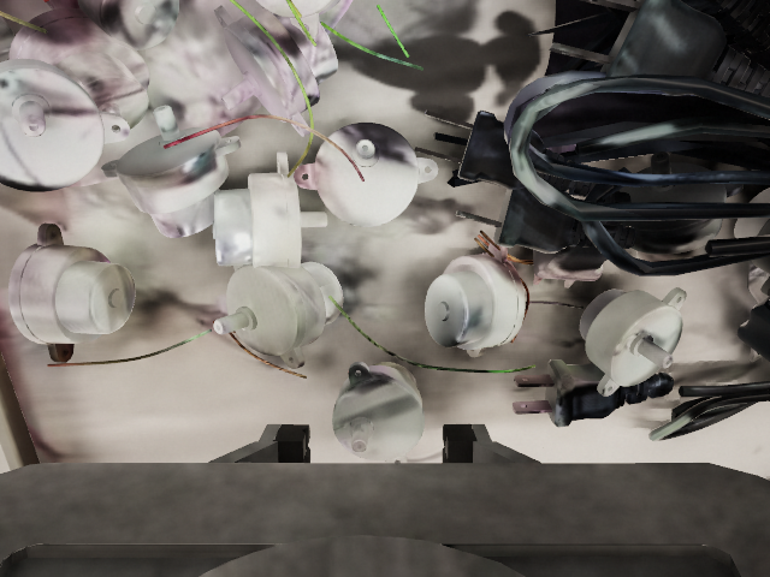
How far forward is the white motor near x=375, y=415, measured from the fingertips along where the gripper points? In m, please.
0.007 m
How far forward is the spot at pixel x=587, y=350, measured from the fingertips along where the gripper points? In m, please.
0.008 m
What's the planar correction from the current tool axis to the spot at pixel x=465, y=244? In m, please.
0.034 m to the right, then 0.068 m up
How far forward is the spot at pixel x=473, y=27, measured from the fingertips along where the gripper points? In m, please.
0.015 m
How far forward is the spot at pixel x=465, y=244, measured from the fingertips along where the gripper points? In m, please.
0.027 m
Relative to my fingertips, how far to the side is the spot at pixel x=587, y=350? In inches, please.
3.0 in to the right
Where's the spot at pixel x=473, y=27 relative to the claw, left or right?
right
